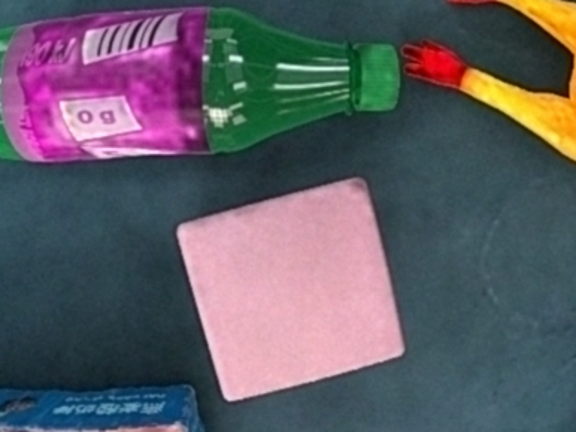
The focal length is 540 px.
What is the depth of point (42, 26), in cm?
20.6
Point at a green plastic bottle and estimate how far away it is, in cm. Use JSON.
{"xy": [208, 66], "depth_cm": 19.5}
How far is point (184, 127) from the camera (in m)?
0.204
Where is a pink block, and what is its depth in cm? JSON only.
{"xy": [252, 271], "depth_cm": 18.7}
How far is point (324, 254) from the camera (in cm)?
18.7
